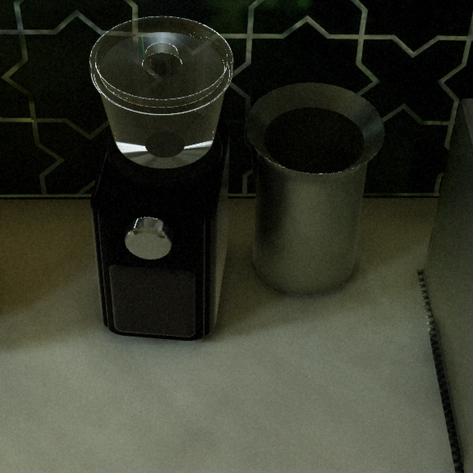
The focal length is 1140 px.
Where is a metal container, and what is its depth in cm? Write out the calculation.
Pixel: (336, 143)
Edges: (312, 83), (324, 292)
Size in the image = √((324 - 312)² + (292 - 83)²) = 209 px
Physical size ≈ 21.0 cm
Distance = focal length · physical size / size in the image = 1140 · 21.0 / 209 = 114.5 cm
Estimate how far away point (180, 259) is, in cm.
101.9
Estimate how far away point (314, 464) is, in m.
1.019
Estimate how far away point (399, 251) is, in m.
1.210
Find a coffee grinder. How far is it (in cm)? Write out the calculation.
Pixel: (158, 145)
Edges: (161, 16), (161, 339)
Size in the image = 339 - 16 = 323 px
Physical size ≈ 30.2 cm
Distance = focal length · physical size / size in the image = 1140 · 30.2 / 323 = 106.6 cm
